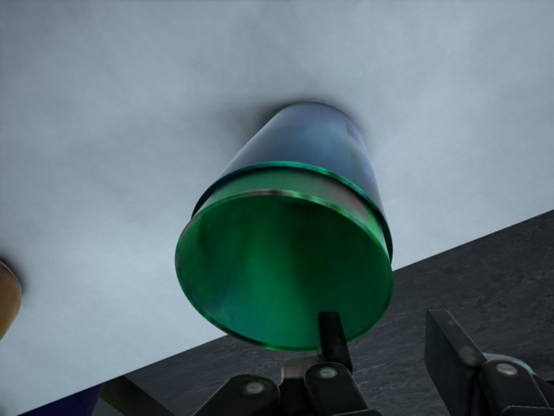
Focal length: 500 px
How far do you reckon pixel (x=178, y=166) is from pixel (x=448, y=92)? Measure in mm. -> about 145 millimetres
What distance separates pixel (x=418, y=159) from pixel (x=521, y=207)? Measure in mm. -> about 61 millimetres
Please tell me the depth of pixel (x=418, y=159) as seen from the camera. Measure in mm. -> about 252 millimetres
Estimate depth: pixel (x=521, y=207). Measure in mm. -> about 259 millimetres
